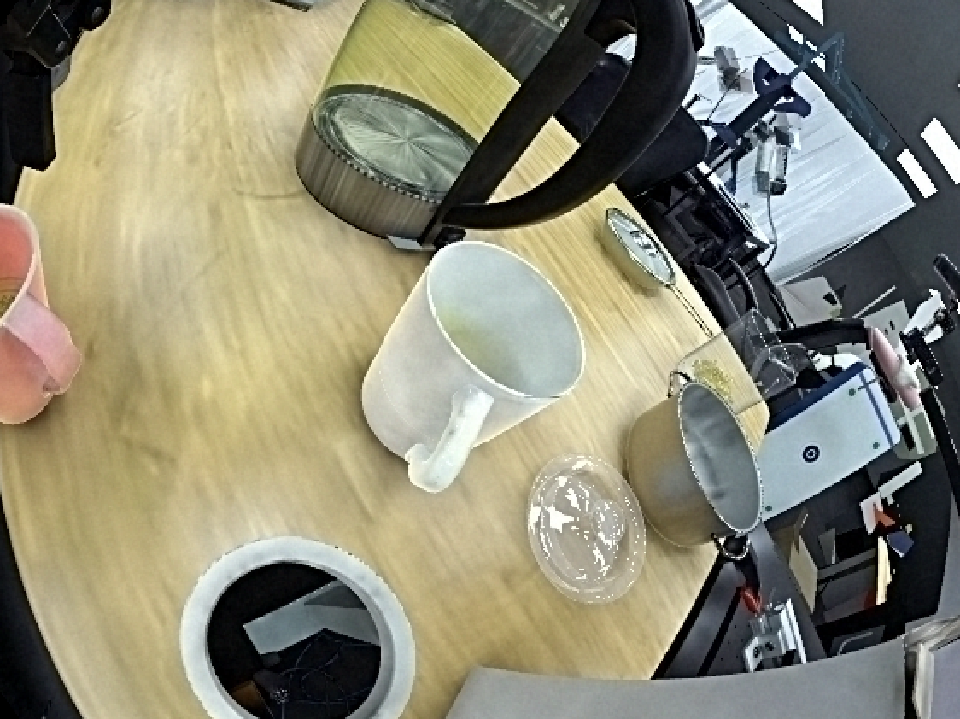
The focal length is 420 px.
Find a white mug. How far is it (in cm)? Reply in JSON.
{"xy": [492, 373], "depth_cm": 21.4}
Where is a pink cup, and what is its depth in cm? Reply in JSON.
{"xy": [36, 345], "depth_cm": 6.2}
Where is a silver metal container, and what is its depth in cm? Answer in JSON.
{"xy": [701, 497], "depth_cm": 22.3}
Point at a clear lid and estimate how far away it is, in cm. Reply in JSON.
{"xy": [600, 555], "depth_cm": 21.3}
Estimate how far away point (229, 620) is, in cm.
56.5
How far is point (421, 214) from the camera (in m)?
0.245
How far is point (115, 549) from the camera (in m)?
0.092
